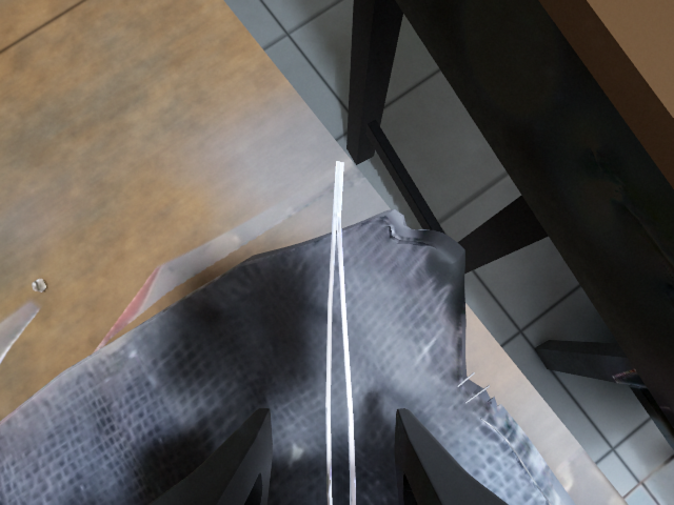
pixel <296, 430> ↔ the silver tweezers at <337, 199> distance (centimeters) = 7.7
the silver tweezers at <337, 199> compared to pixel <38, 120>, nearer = silver tweezers at <337, 199>
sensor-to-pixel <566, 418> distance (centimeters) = 98.0
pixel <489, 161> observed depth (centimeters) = 108.6
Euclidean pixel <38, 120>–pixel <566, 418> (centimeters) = 109.9
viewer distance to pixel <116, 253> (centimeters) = 19.4
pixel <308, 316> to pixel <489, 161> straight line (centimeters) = 104.6
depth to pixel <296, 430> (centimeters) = 14.2
